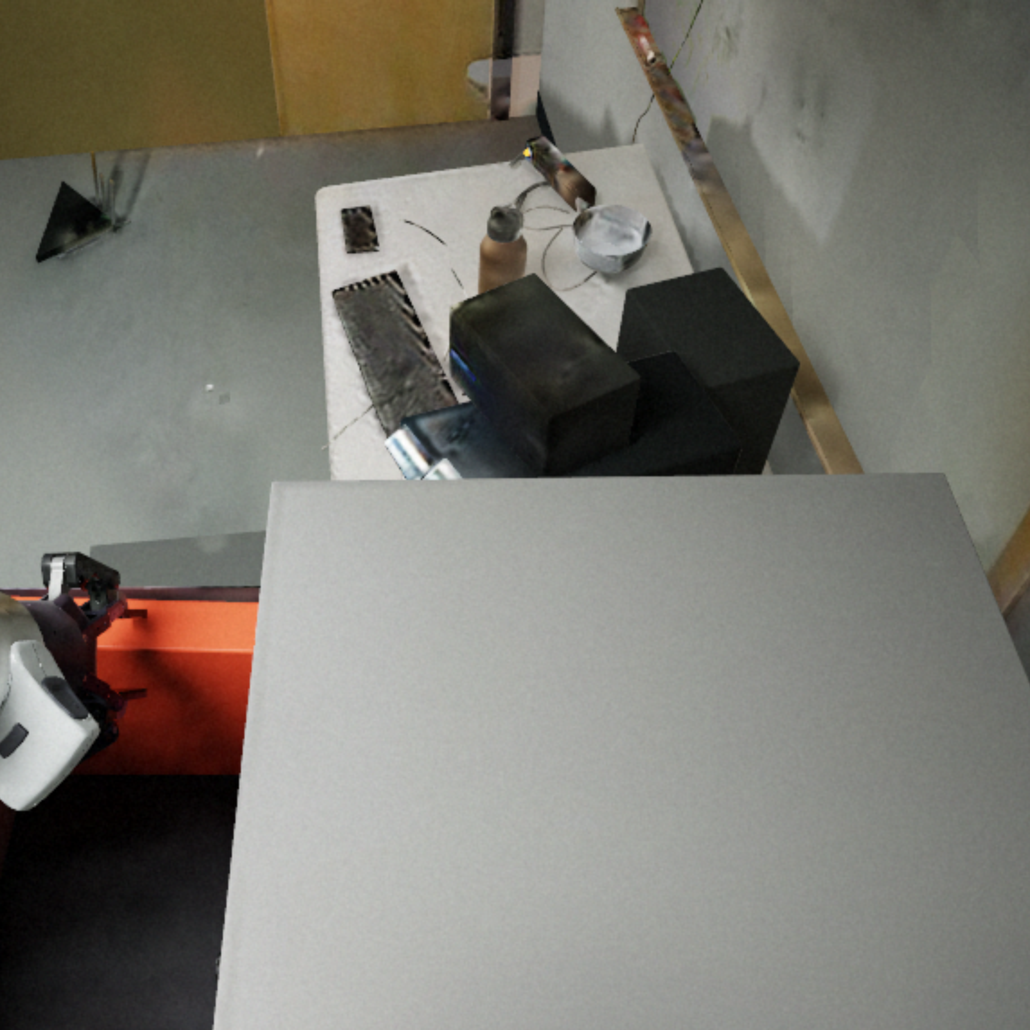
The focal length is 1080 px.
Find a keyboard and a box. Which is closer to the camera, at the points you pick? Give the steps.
Keyboard: at (385, 347), depth ≈ 207.8 cm
Box: at (590, 405), depth ≈ 126.5 cm
Depths: 126.5 < 207.8
Answer: box
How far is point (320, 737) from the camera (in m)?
0.642
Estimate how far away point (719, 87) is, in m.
2.034
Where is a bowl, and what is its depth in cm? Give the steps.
Pixel: (617, 229)
Edge pixels: (573, 239), (650, 239)
Apparent span = 650 - 573 = 77 px
True span ≈ 15.4 cm
Depth = focal length · true span / apparent span = 1080 · 15.4 / 77 = 216.0 cm
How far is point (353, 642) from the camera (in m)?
0.683
